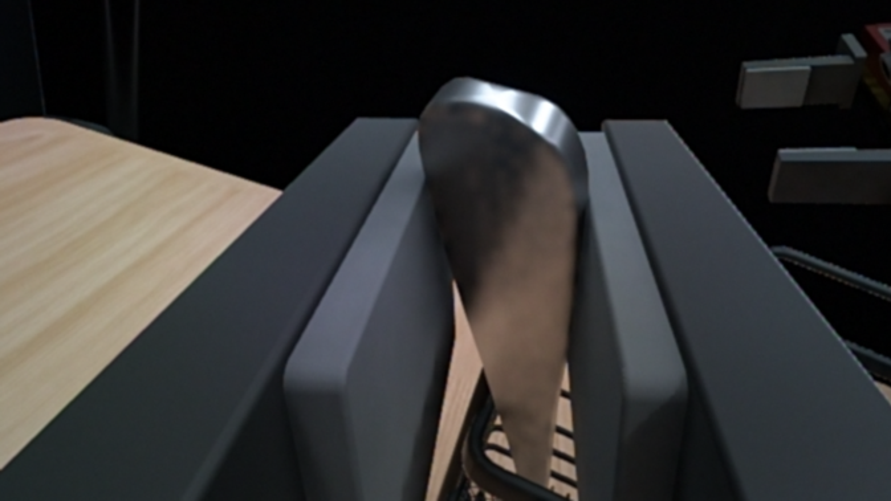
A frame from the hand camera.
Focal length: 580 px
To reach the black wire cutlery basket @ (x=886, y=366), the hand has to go right.
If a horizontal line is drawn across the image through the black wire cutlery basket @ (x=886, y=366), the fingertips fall above it.
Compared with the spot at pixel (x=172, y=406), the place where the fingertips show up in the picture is higher.
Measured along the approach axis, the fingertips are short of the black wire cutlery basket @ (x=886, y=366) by 6.2 centimetres.
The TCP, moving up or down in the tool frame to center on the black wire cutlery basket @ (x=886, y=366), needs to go 7.0 centimetres down.
